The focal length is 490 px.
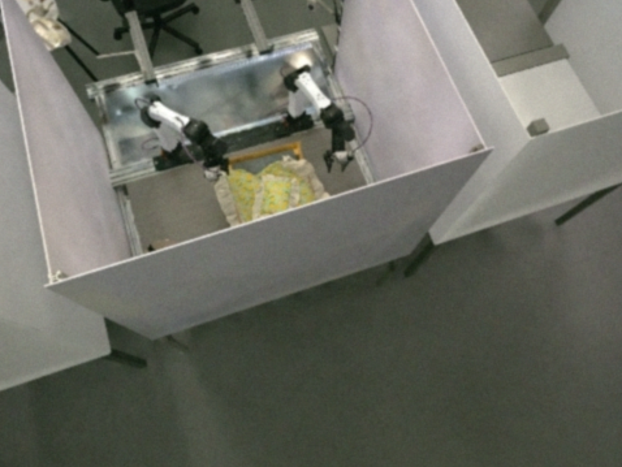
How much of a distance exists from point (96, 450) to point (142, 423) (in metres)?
0.27

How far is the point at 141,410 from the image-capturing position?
2724 millimetres

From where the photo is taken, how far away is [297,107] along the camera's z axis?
7.427ft

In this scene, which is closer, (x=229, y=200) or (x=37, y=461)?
(x=229, y=200)

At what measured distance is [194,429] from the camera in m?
2.70

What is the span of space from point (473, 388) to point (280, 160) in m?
1.73

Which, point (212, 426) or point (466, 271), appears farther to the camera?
point (466, 271)

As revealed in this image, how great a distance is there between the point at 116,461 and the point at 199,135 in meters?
1.86

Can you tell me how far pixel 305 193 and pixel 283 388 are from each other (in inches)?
47.81

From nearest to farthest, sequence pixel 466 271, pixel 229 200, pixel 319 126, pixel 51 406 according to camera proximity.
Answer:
1. pixel 229 200
2. pixel 319 126
3. pixel 51 406
4. pixel 466 271

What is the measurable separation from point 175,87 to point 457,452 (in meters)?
2.49

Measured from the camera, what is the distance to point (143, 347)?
2.84 metres

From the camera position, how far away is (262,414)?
2745 millimetres

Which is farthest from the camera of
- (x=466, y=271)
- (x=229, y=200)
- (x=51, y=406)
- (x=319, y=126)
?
(x=466, y=271)

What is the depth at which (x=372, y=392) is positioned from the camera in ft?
9.22

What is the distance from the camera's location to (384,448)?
271.3cm

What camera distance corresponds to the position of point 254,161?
232.8 cm

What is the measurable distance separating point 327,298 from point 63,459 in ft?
5.53

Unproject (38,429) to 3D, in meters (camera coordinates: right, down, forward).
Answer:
(-1.486, 1.071, 2.668)

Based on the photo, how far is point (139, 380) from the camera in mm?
2776

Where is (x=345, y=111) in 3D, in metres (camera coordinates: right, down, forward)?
(0.178, -0.630, 2.539)

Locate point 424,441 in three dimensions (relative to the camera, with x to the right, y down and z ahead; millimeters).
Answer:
(636, 1162, 2734)
